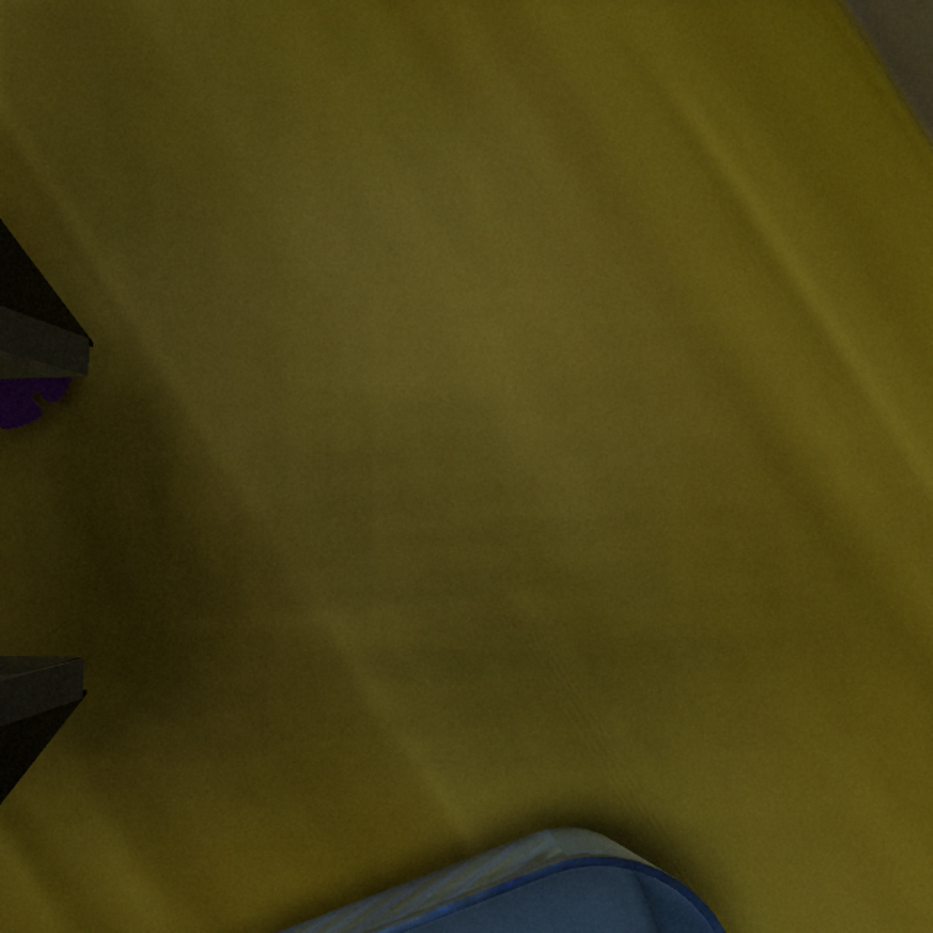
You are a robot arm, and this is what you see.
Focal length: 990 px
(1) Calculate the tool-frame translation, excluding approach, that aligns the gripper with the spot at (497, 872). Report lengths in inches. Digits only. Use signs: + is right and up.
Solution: +2.9, -2.6
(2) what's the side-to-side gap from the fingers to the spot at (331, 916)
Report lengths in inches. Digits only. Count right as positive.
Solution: +1.5
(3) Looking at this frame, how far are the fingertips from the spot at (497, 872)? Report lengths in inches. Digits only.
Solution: 4.2
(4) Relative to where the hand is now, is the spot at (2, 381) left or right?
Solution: left
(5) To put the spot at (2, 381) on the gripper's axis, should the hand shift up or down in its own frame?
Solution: up
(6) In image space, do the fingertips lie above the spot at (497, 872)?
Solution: yes
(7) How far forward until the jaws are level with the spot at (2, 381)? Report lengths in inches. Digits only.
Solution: 1.9
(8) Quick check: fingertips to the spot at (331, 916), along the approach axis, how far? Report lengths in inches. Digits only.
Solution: 2.2
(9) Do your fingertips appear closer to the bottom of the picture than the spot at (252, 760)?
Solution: no
